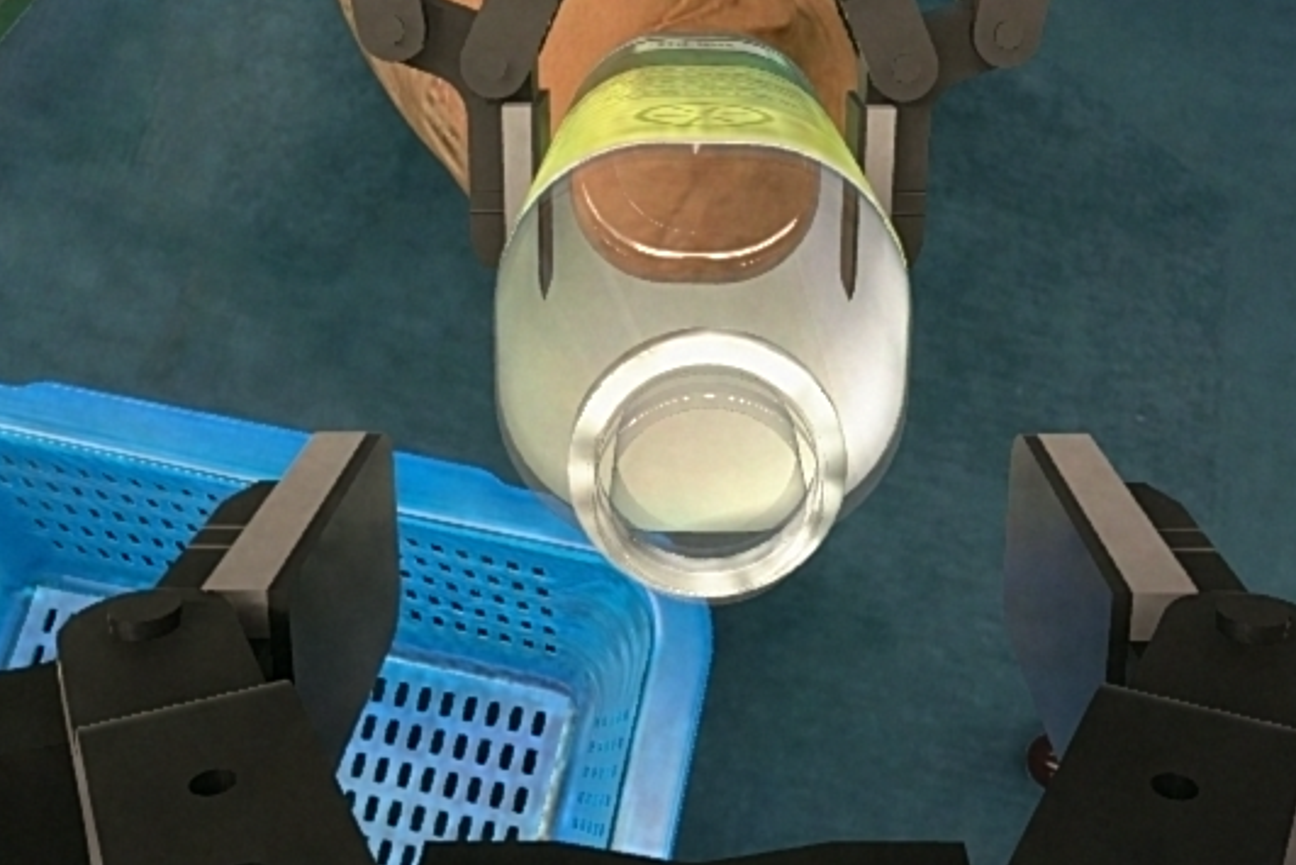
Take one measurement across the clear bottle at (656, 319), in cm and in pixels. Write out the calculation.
Physical size ≈ 5.7 cm
Edges: (492, 319), (913, 319)
Size in pixels = 913 - 492 = 421 px
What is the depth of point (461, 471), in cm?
41.1
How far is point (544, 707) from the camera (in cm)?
48.6
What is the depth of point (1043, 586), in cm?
13.8
